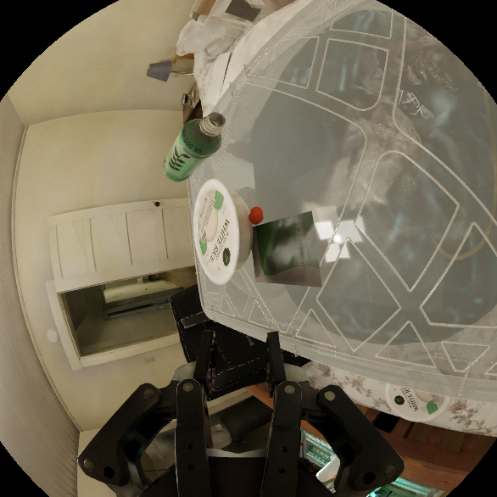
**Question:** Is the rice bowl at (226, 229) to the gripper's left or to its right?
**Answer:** left

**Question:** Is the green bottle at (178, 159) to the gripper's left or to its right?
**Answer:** left

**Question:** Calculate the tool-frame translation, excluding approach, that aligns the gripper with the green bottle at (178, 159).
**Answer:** left by 10.7 cm and up by 12.2 cm

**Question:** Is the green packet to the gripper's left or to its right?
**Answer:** right

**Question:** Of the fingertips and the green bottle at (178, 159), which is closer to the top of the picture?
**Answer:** the green bottle at (178, 159)

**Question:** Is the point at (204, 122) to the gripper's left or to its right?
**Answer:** left

